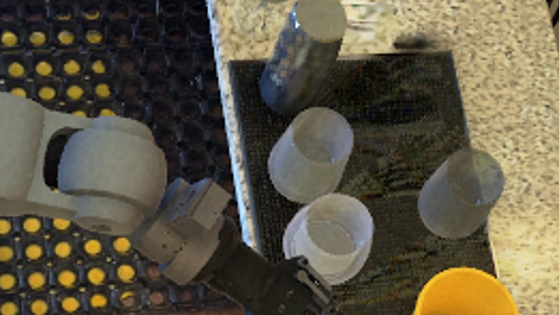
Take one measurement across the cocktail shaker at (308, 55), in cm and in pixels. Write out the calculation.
True size ≈ 7.4 cm
Endpoints: (274, 42), (333, 65)
Size in the image = sqrt((333 - 274)^2 + (65 - 42)^2) = 63 px
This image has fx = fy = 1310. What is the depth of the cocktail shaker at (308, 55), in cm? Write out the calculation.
Distance from the camera = focal length * true size / size in the image = 1310 * 7.4 / 63 = 153.9 cm
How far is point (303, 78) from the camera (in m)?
1.54
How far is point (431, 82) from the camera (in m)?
1.70
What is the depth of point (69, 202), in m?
1.13
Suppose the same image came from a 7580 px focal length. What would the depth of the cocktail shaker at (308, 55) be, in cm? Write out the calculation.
Distance from the camera = focal length * true size / size in the image = 7580 * 7.4 / 63 = 890.3 cm
